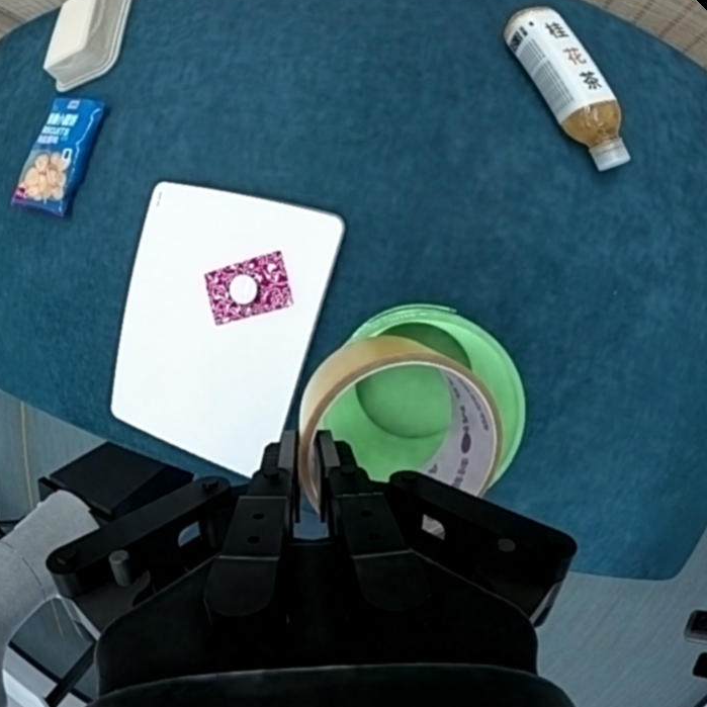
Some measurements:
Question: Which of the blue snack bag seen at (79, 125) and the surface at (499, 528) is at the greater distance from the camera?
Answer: blue snack bag seen at (79, 125)

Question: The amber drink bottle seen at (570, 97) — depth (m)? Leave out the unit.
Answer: 0.259

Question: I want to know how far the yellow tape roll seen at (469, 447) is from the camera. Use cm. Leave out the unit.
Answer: 17.5

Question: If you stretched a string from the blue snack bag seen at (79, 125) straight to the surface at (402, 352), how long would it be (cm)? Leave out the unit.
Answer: 49.4

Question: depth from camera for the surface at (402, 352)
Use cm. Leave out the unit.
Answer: 14.1

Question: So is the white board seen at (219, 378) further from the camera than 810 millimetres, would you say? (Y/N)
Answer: N.

